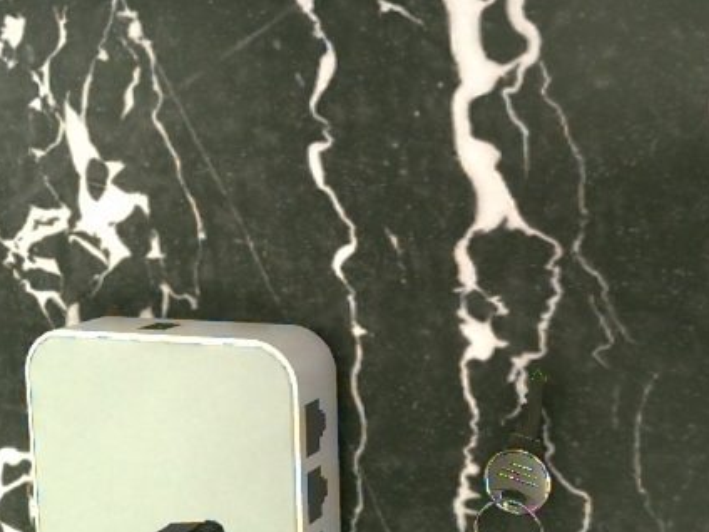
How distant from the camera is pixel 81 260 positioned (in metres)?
0.310

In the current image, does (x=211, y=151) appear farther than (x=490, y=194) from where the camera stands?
Yes

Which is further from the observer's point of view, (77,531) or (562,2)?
(77,531)

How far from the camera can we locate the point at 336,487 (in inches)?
11.22

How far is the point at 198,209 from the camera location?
29.6 cm

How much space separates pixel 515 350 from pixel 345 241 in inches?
1.81

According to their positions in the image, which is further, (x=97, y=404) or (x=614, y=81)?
(x=97, y=404)

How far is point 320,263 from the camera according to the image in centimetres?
28.5

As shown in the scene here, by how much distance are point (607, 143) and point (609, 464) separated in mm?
68

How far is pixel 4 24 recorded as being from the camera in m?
0.311

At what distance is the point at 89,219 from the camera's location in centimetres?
30.8

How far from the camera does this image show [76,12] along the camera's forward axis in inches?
11.91

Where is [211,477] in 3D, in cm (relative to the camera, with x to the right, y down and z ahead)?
(-3.2, 4.7, 27.5)

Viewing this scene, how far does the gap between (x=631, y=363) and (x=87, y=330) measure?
0.121m

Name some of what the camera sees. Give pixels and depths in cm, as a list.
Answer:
- small silver key [512,472]: 27.0 cm

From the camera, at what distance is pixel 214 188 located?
0.293 meters

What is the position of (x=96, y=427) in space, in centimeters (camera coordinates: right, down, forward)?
(-5.9, 3.7, 28.6)

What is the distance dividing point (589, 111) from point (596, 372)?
0.055 m
